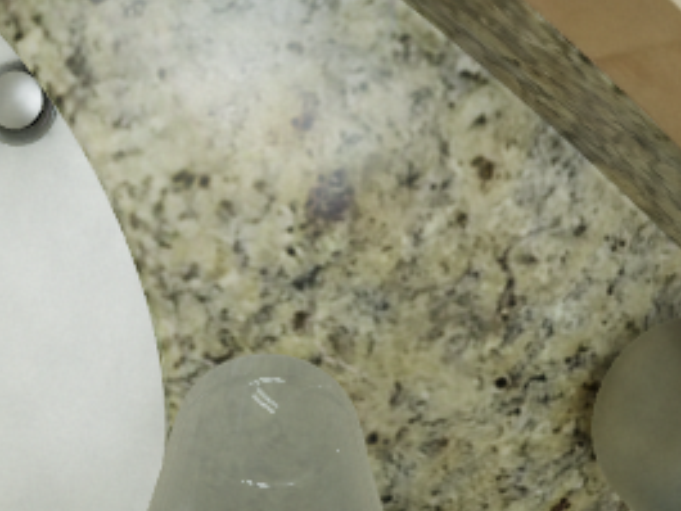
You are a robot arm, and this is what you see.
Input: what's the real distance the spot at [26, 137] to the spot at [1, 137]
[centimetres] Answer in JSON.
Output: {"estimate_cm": 1.8}
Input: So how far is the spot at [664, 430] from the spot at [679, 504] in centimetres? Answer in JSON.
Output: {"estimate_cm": 2.8}
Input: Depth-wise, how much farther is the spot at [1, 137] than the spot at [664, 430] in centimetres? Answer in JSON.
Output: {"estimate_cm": 17.0}
